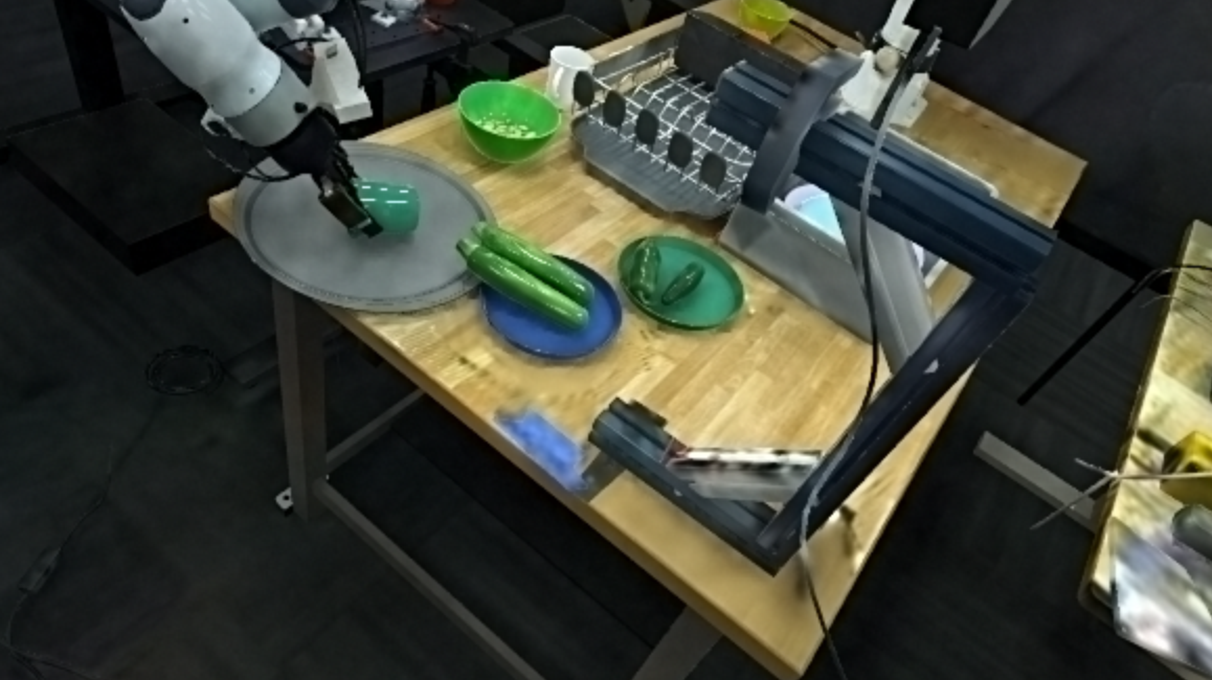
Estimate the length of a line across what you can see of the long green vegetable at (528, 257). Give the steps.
Actual span: about 17.7 cm
Edges: (475, 225), (594, 298)
Apparent span = sqrt((594 - 475)^2 + (298 - 225)^2) = 140 px
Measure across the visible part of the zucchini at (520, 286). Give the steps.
Actual span: about 19.0 cm
Edges: (456, 246), (585, 327)
Apparent span = sqrt((585 - 456)^2 + (327 - 246)^2) = 152 px
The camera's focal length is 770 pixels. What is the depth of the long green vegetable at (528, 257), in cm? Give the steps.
Distance = focal length * actual span / apparent span = 770 * 17.7 / 140 = 97.3 cm
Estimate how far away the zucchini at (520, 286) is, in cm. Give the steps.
Distance = focal length * actual span / apparent span = 770 * 19.0 / 152 = 96.2 cm
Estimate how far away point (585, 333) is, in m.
0.972
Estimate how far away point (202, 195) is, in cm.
188.4
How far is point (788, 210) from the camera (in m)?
1.064
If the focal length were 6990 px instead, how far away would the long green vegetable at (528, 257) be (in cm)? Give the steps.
Distance = focal length * actual span / apparent span = 6990 * 17.7 / 140 = 883.7 cm
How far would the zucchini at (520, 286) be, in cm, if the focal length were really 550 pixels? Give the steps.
Distance = focal length * actual span / apparent span = 550 * 19.0 / 152 = 68.8 cm
